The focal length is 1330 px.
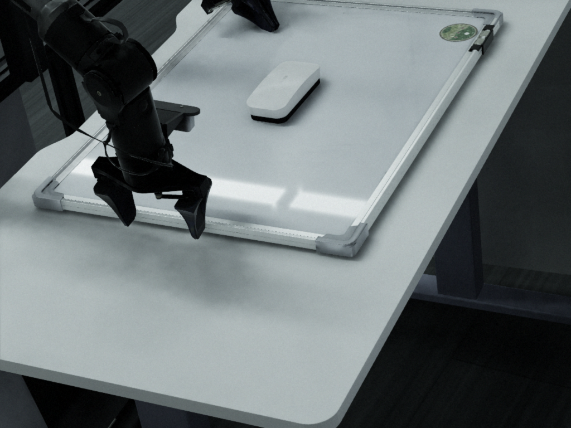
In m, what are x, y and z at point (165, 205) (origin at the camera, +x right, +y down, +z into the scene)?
(-0.149, -0.011, 1.649)

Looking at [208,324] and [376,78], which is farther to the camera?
[376,78]

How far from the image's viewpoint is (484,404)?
7.781 ft

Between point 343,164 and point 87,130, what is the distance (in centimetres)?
39.8

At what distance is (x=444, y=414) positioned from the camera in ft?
7.76

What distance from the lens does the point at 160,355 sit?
143.5 centimetres

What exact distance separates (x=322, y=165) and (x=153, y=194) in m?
0.22

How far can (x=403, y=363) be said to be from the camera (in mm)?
2491

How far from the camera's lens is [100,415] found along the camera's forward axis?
2.30 m

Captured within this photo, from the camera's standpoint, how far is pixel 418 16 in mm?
1975

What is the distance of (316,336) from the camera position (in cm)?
142.5

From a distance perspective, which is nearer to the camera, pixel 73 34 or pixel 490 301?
pixel 73 34

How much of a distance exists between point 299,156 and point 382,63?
25.0 cm

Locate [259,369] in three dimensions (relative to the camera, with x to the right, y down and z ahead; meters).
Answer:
(-0.027, 0.163, 1.394)

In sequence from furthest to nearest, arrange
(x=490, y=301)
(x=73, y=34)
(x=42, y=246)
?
(x=490, y=301)
(x=42, y=246)
(x=73, y=34)

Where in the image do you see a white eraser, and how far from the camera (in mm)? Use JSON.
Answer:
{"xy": [271, 103], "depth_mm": 1769}

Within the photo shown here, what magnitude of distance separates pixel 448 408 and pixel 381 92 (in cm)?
78.2

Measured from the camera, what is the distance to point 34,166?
179.7cm
